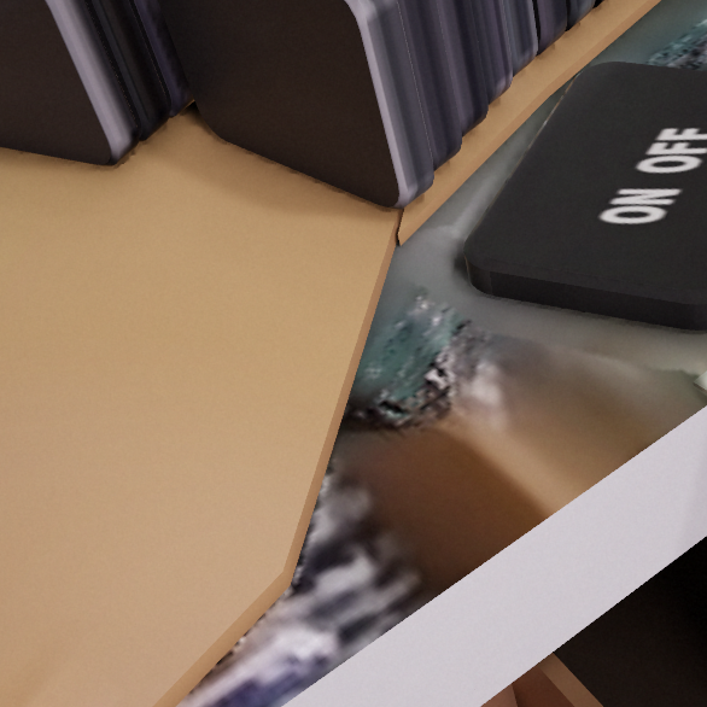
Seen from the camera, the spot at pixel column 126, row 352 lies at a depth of twenty-six centimetres.
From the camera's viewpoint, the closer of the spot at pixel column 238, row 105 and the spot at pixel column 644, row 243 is the spot at pixel column 644, row 243.
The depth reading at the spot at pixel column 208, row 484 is twenty-two centimetres.
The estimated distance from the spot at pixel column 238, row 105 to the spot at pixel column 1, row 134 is nine centimetres.
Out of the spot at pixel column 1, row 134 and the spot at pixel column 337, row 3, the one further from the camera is the spot at pixel column 1, row 134.
